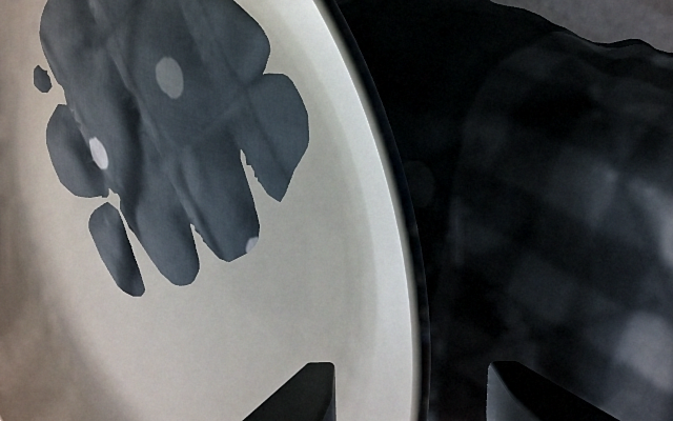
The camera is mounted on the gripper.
(1) Is pixel [24, 139] leftward or rightward of the gripper?
a. left b. right
Solution: a
(2) I need to center on pixel [213, 87]. Shift left or right?
a. left b. right
Solution: a
(3) Which vertical adjustment, up or down in the camera picture, aims the jaws straight at pixel [213, 87]?
a. down b. up
Solution: b
(4) what's the forward distance to pixel [24, 139] from the fingertips along the gripper's axis
a. 63 centimeters b. 37 centimeters c. 13 centimeters d. 22 centimeters
Solution: c
